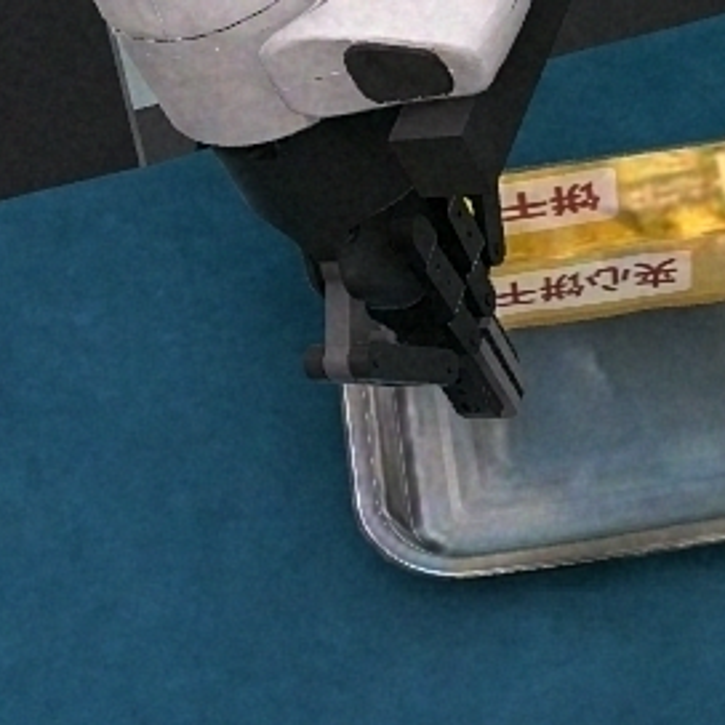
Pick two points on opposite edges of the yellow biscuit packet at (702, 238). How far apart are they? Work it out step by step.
Physical span ≈ 5.8 cm
Opposite edges: (688, 149), (712, 300)
Span in pixels = √((712 − 688)² + (300 − 149)²) = 153 px
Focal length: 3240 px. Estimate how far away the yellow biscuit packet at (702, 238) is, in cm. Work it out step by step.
Depth = focal length × physical span ÷ span in pixels = 3240 × 5.8 ÷ 153 = 122.8 cm
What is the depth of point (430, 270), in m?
1.061
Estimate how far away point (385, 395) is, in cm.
122.7
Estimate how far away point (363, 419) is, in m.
1.207
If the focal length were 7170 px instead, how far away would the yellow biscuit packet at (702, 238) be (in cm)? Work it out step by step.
Depth = focal length × physical span ÷ span in pixels = 7170 × 5.8 ÷ 153 = 271.8 cm
